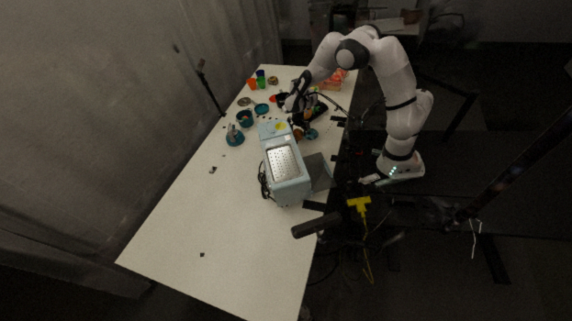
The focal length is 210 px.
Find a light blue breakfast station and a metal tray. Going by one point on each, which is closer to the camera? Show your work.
Light blue breakfast station: pixel (312, 171), depth ≈ 117.1 cm
Metal tray: pixel (276, 163), depth ≈ 103.7 cm
Comparison: 103.7 < 117.1
Closer to the camera: metal tray
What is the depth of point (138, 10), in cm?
120.5
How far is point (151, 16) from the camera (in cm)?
128.4
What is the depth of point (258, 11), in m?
2.426
